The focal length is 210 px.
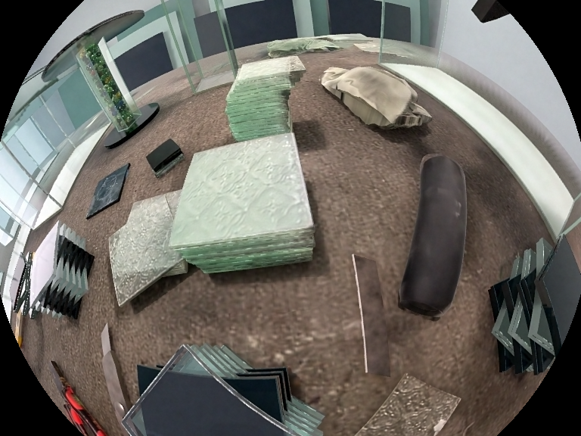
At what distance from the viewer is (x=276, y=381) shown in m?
0.078

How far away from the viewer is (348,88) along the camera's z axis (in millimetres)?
237

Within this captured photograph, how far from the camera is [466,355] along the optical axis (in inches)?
3.89

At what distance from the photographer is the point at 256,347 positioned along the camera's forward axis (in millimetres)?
131

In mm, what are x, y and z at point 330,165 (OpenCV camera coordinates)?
(44, -58, 219)

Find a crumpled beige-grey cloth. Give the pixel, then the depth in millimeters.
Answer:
[386, 101], 205 millimeters

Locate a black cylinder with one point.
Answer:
(435, 226)

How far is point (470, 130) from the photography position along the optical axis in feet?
0.809

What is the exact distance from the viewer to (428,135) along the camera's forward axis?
23.9cm

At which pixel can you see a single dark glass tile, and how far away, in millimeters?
(108, 197), 239 millimeters

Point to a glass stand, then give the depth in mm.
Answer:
(128, 123), 355 mm

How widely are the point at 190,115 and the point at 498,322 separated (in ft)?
1.744

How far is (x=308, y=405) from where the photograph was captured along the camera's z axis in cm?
10.2

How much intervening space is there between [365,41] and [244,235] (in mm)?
1027

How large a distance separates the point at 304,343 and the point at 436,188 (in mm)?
164

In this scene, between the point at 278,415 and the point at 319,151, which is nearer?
the point at 278,415

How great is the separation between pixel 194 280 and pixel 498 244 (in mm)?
315

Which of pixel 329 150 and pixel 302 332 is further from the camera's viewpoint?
pixel 329 150

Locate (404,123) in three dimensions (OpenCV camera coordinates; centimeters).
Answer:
(14.0, -11.7, 20.9)

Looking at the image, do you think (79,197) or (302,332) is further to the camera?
(79,197)

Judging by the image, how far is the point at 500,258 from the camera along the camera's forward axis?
13.4 centimetres
